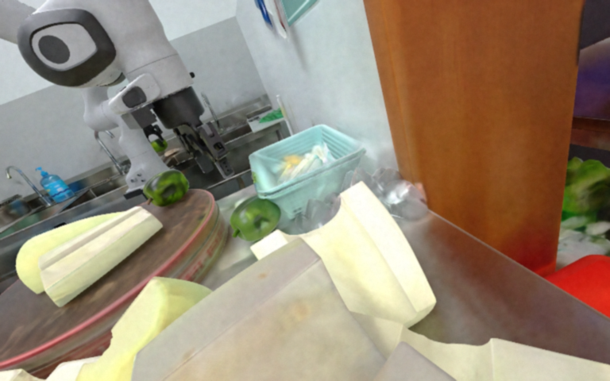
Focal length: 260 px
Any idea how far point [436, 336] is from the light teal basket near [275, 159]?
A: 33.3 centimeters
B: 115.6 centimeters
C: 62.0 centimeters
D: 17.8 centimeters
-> C
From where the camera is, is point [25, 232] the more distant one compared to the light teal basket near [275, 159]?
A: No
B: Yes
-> B
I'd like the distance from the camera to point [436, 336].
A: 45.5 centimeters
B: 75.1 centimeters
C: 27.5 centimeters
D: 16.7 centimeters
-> C
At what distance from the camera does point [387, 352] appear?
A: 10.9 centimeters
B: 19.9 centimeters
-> B
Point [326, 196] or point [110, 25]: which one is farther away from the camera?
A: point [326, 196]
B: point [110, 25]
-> A
